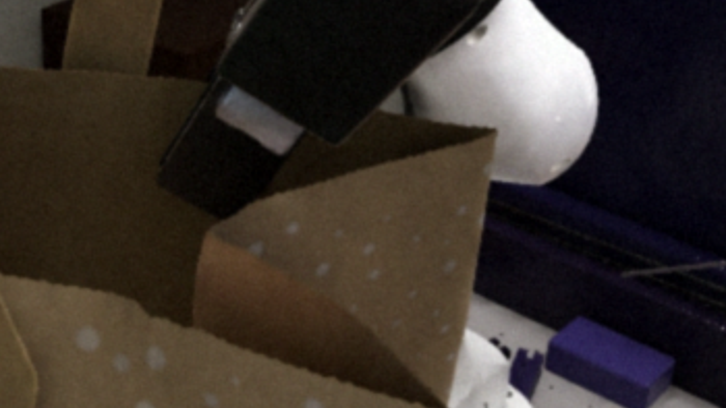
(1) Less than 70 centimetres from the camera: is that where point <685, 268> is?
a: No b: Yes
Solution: a
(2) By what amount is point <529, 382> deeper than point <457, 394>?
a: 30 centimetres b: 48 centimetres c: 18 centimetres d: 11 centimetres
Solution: c
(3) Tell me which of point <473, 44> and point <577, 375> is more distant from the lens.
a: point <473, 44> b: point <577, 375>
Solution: b
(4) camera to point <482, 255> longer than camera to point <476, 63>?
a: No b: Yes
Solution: b
